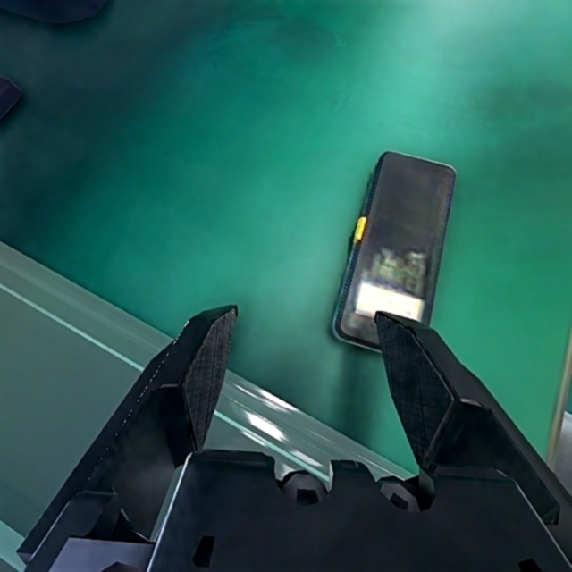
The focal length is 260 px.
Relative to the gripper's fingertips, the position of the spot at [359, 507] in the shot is lower.
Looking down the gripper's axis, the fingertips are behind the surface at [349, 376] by 0.8 cm.
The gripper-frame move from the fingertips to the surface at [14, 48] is 22.0 cm left, 12.5 cm up and 15.4 cm forward.
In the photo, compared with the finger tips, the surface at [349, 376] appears lower.
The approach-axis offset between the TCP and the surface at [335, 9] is 18.8 cm.
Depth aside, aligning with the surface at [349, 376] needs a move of 2.3 cm right and 5.0 cm down.
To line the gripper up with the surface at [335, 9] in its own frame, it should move 2.2 cm right and 15.5 cm up.
